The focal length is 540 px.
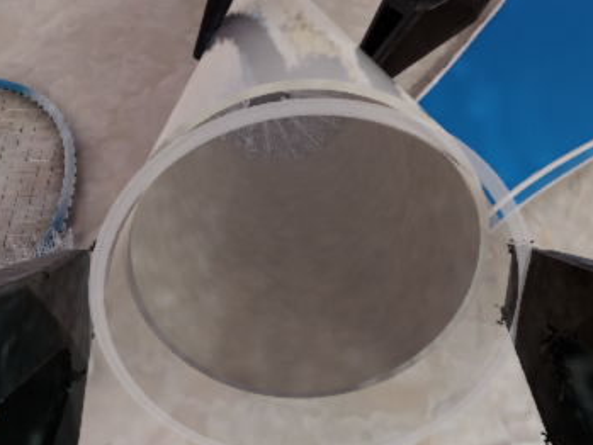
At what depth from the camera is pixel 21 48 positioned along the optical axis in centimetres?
44.5

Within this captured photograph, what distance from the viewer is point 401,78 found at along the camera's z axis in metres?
0.452

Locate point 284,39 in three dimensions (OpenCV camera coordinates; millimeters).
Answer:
(-3, -41, 117)

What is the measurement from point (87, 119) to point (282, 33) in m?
0.327

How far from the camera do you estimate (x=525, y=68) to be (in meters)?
0.426

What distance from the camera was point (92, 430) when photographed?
29.7 cm

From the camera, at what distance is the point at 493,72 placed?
42.1 cm

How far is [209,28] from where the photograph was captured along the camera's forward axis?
21.3 cm

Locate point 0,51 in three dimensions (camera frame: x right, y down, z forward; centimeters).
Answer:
(-25.9, -14.9, 44.1)

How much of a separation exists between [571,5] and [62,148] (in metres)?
0.446

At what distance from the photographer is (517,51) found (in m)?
0.440

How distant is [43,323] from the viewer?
5.9cm

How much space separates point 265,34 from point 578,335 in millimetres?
92

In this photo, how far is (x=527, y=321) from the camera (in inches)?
3.21

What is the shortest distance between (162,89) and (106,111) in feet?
0.161

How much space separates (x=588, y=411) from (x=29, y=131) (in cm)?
41.8

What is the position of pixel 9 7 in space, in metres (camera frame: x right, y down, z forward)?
(-0.270, -0.202, 0.471)
